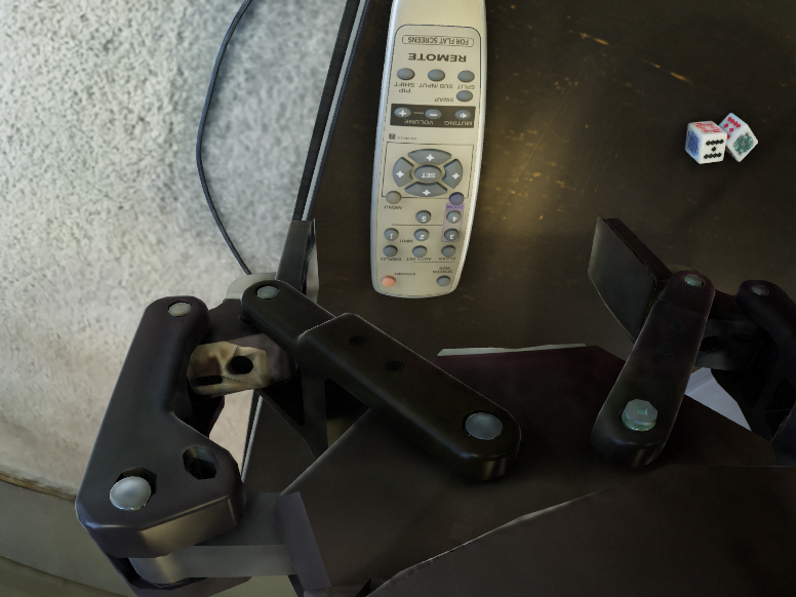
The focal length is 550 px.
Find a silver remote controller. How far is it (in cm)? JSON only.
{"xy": [415, 101], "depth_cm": 21.0}
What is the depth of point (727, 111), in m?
0.231
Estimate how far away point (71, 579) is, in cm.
101.9
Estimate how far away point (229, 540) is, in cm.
6.9
